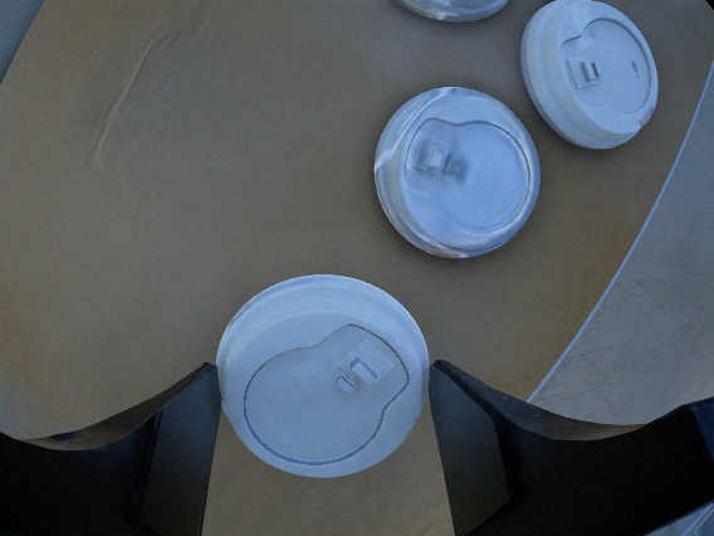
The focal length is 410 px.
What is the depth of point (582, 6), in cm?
12.7
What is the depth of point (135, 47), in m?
0.16
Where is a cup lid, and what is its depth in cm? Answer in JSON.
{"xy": [580, 48], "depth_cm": 13.7}
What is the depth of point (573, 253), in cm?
18.9
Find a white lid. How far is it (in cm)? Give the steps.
Pixel: (282, 375)
Edges: (220, 388), (428, 362)
Size in the image = sqrt((428 - 220)^2 + (388 - 362)^2) = 210 px
Actual size ≈ 7.4 cm
Distance = focal length * actual size / size in the image = 410 * 7.4 / 210 = 14.4 cm
